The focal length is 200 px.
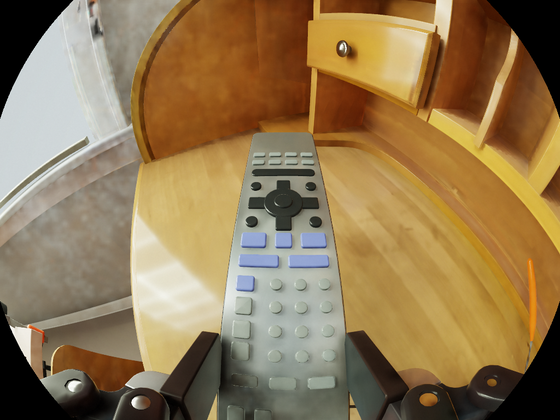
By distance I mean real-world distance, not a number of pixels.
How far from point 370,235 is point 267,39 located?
0.39 meters

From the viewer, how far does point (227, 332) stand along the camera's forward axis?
0.07 m

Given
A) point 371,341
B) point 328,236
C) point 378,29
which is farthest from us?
point 378,29

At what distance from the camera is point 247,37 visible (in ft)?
0.92

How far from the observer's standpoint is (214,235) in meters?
0.24

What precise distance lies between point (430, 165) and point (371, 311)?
0.28 metres

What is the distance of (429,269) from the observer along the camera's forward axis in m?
0.20

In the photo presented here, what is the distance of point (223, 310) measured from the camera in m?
0.07

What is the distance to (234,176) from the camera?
31.7 cm

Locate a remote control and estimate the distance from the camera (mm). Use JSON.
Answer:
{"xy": [295, 277], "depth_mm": 85}

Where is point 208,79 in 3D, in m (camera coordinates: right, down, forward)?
(-0.135, -0.246, 0.309)

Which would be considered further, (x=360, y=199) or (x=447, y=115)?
(x=360, y=199)

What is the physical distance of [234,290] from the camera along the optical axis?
0.265 feet

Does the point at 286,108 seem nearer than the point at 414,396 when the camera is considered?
No

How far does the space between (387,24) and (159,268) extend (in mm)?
372

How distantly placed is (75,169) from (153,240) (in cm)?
37.0

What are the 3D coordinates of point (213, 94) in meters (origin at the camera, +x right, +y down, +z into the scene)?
(-0.130, -0.225, 0.336)

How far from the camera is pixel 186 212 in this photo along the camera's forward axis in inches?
10.58
